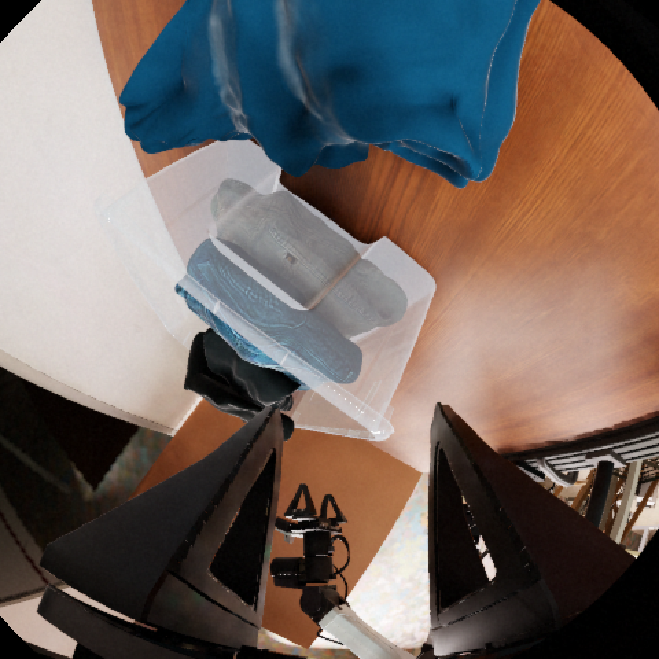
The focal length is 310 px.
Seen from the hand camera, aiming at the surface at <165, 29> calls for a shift up.
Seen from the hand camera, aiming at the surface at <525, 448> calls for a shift down.
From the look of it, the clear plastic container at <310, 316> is 190 millimeters from the camera.
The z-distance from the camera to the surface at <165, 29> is 94 millimeters.
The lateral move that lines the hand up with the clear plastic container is 25 millimeters to the left.
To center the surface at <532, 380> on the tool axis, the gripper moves 192 millimeters to the right and 100 millimeters down.
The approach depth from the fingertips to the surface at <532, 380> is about 150 millimeters.
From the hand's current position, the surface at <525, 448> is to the right.
